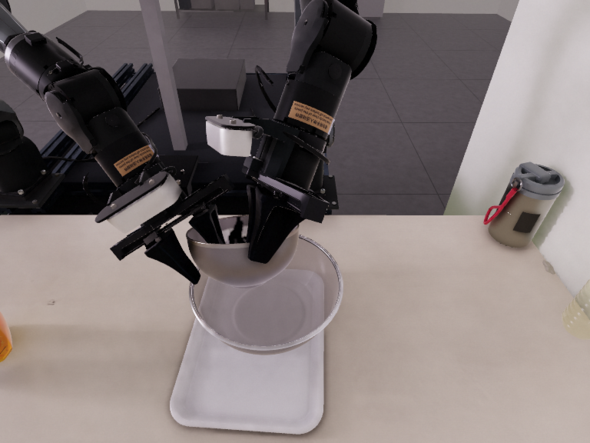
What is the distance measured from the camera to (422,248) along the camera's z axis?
0.702 m

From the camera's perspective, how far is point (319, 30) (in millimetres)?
319

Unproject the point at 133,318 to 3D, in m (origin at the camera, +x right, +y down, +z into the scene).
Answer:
(-0.252, 0.151, 0.578)

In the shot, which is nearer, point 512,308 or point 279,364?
point 279,364

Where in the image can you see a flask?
[538,195]

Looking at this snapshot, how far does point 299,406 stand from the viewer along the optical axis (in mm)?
478

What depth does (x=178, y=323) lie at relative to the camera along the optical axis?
1.878 ft

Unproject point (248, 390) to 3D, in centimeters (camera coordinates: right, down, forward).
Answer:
(-6.2, 22.4, 49.3)

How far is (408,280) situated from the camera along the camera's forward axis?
64.2cm

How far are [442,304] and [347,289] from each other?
0.155 meters

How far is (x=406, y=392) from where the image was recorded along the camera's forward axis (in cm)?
49.5

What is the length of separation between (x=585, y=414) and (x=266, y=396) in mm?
411

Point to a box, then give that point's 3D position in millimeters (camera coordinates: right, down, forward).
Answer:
[210, 74], at (-264, -459, 1163)

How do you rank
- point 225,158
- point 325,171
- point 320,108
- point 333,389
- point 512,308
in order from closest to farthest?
point 320,108, point 333,389, point 512,308, point 325,171, point 225,158

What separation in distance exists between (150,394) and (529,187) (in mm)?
665

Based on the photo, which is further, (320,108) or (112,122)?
(112,122)

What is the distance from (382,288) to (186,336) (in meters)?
0.325

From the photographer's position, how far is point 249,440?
0.450 metres

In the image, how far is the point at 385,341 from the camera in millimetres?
553
